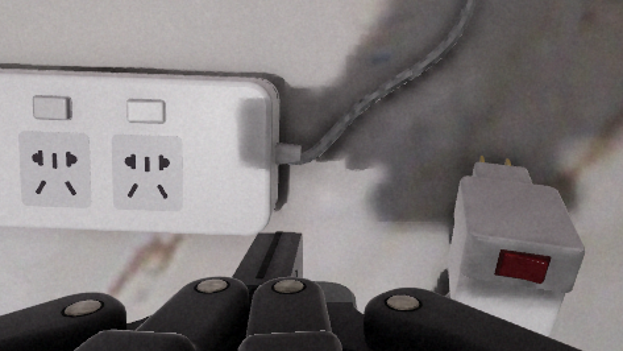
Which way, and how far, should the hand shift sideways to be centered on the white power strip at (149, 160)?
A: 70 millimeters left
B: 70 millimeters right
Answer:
A
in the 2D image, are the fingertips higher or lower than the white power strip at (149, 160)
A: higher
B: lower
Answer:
B
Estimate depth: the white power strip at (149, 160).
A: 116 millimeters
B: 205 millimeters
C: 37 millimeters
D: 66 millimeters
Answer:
B
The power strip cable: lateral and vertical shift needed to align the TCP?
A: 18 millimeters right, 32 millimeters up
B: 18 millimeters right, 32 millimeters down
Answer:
A
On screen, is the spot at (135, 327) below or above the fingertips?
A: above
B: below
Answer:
B
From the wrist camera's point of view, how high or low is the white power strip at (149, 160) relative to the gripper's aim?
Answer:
18 millimeters up
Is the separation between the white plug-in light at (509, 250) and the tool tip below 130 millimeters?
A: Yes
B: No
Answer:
A
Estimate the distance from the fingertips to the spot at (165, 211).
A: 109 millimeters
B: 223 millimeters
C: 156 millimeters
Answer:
A
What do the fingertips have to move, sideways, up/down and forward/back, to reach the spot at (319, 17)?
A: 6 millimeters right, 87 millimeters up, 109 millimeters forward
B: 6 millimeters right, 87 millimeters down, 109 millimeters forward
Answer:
A
